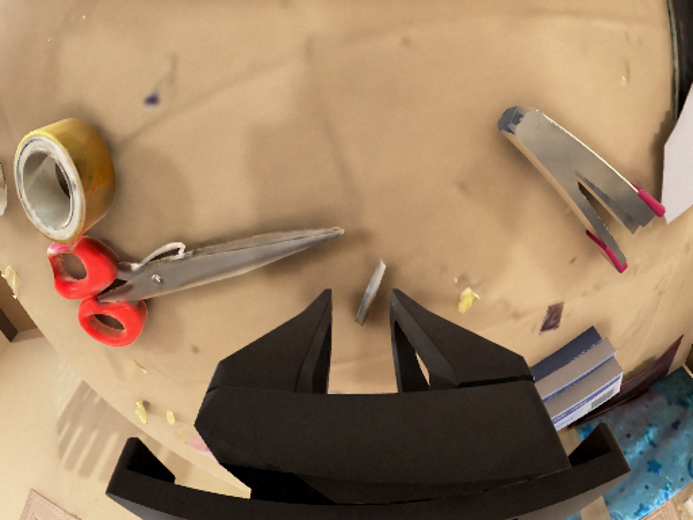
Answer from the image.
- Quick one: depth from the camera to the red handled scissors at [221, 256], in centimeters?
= 12.2
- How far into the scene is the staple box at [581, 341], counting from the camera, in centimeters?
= 16.0
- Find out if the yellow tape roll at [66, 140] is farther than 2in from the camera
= yep
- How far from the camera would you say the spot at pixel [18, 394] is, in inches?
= 31.0
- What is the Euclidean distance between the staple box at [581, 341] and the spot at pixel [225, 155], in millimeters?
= 223
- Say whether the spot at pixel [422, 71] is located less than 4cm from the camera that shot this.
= nope
